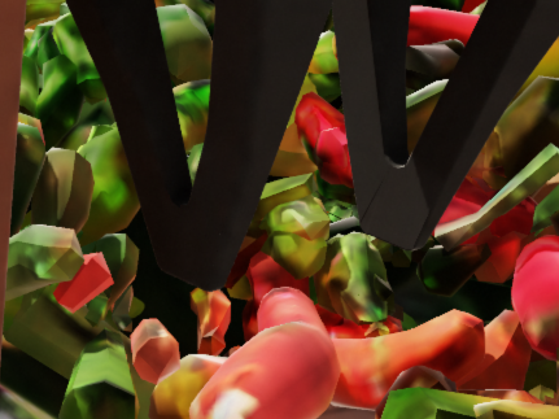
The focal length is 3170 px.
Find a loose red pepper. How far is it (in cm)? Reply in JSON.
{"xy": [300, 380], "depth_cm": 73.1}
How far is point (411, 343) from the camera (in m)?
0.79
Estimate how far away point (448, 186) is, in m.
0.57
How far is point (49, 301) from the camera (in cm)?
75.6
